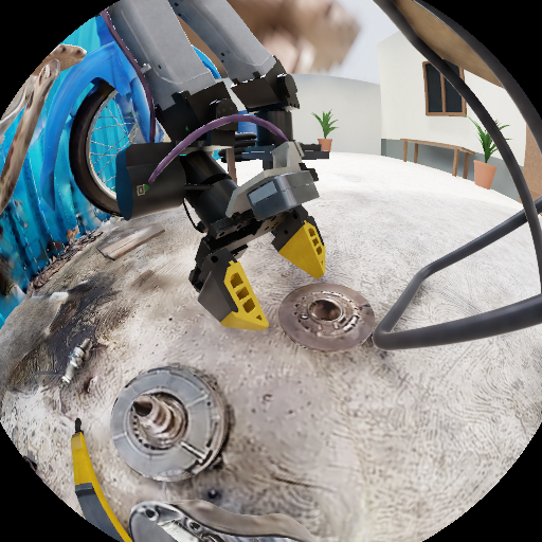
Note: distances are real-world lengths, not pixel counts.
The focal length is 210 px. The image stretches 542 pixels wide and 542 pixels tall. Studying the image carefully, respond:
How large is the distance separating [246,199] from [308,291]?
114 mm

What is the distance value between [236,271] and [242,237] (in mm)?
53

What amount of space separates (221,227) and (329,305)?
0.128 meters

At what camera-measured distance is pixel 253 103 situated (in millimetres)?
267

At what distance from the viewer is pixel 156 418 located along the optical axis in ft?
0.355

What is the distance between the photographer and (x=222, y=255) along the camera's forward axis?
162 mm

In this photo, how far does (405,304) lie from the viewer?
0.205 metres

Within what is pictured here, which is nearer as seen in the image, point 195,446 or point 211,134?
point 195,446

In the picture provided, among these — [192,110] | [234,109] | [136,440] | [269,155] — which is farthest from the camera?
[269,155]

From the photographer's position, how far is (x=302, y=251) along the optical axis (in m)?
0.245

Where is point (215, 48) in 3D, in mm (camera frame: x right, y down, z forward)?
(-74, -295, 165)

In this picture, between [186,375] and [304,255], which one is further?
[304,255]

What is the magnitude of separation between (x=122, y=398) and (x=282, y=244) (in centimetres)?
24.1

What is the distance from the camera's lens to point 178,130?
0.188 metres

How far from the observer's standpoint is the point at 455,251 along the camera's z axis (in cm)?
20.3

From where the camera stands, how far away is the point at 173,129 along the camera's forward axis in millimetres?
189

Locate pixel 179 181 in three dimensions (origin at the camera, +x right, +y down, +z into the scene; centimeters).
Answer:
(-8.8, -8.6, 18.0)
